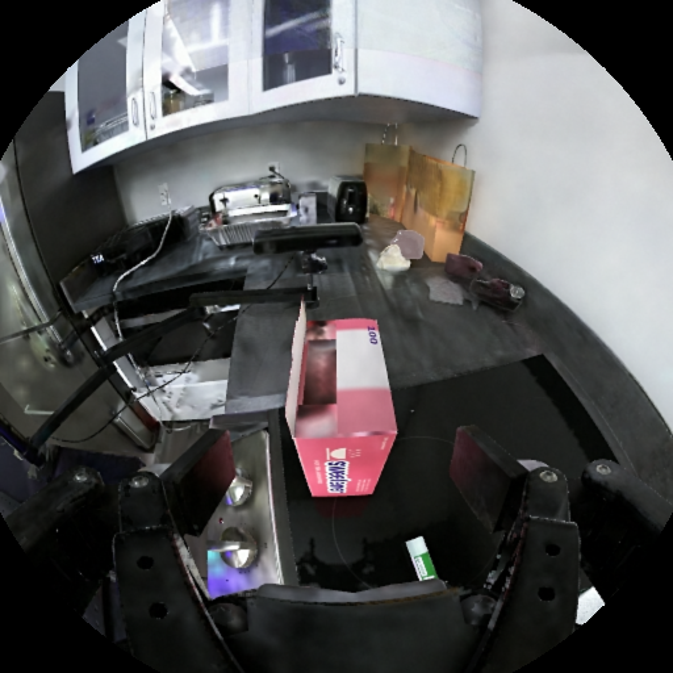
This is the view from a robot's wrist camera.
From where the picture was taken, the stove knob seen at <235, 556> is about 19.1 cm away.
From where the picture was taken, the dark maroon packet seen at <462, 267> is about 63.0 cm away.
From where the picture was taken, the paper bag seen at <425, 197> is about 73.8 cm away.
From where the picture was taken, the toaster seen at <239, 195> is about 90.7 cm away.
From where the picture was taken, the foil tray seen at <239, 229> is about 75.6 cm away.
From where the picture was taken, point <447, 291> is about 59.9 cm away.
